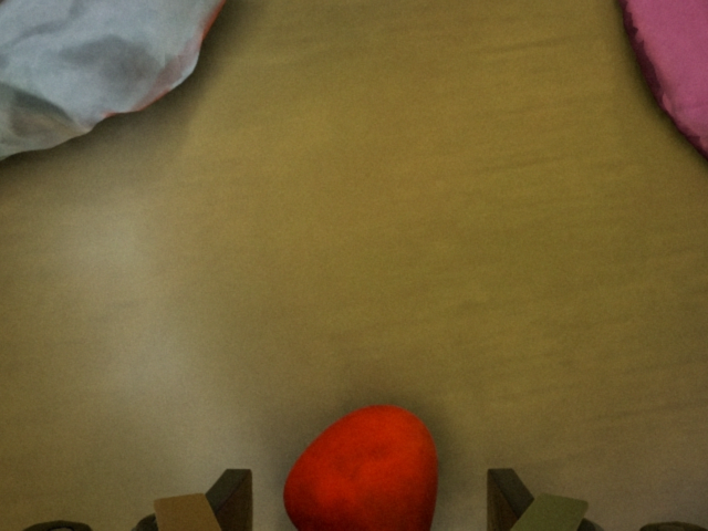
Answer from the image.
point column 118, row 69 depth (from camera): 17.4 cm
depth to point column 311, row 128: 19.8 cm
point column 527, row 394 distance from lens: 19.2 cm
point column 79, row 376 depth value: 19.7 cm
